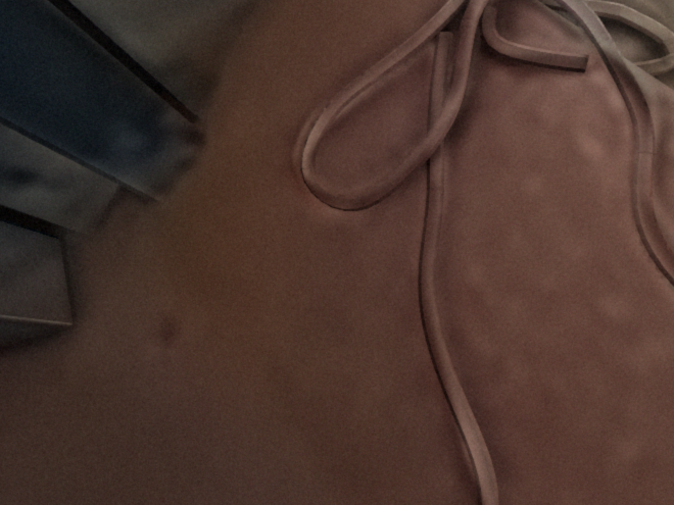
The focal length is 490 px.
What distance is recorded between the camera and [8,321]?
190 mm

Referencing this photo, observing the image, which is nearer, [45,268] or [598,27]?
[598,27]

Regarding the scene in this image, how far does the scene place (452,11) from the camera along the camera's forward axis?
196 mm

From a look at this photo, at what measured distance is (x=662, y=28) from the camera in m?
0.198

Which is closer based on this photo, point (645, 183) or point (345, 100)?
point (645, 183)

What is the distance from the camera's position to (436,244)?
17.9cm

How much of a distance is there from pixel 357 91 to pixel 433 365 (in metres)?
0.113

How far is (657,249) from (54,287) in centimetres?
23.1

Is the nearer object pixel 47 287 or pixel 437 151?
pixel 437 151

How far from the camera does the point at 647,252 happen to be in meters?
0.160

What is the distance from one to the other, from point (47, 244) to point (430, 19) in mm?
188

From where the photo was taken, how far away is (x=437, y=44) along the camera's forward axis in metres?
0.198

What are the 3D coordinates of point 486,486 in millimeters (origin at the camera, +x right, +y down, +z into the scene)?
(48, 75, 156)

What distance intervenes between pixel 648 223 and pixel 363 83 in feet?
0.387

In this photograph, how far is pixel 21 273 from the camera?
199 mm

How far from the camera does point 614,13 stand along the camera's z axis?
208mm

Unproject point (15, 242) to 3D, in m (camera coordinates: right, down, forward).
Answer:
(-0.129, -0.004, 0.202)
